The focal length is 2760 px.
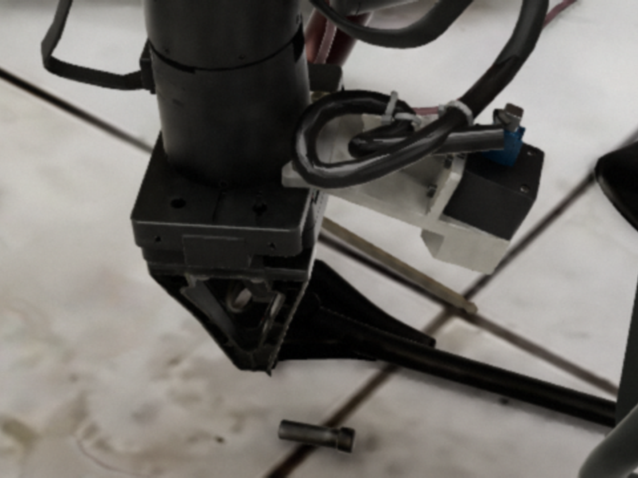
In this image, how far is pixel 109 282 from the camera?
1.221 meters

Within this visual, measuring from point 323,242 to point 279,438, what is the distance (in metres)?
0.127

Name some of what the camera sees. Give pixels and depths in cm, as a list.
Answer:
- black kickstand (360, 324): 118.5 cm
- small metal bolt (317, 437): 114.4 cm
- long thin rod (402, 266): 122.7 cm

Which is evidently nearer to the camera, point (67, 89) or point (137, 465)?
point (137, 465)

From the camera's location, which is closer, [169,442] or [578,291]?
[169,442]

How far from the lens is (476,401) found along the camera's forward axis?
117.2 centimetres

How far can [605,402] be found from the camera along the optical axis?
1.155 metres

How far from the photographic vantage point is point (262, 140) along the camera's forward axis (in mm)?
1014

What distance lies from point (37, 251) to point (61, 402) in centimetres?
9.6

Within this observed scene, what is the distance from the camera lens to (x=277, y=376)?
46.45 inches

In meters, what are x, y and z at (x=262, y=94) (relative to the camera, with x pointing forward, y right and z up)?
(1.002, -0.020, 0.052)

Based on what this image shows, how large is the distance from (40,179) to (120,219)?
0.046 metres

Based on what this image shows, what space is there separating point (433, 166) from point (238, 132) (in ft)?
0.256

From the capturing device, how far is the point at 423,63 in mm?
1344

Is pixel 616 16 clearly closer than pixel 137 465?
No

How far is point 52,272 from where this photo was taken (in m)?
1.224

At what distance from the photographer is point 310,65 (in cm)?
108.0

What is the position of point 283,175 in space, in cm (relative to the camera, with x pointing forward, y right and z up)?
(102.3, -1.3, 2.3)
